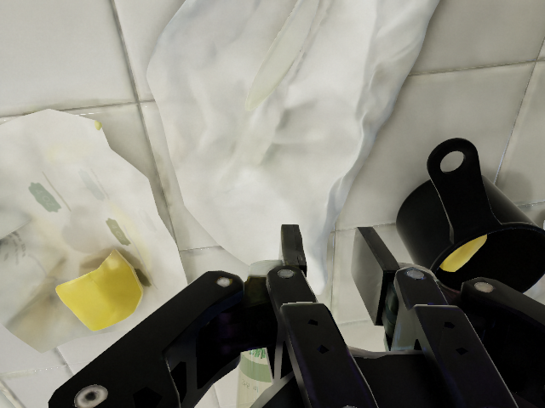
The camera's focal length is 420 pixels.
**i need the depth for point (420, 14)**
Close to 7.9 in.

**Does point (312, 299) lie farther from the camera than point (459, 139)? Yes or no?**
no

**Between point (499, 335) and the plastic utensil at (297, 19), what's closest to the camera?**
Should be point (499, 335).

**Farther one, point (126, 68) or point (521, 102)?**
That would be point (521, 102).

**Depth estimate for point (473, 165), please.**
That's 8.0 in.

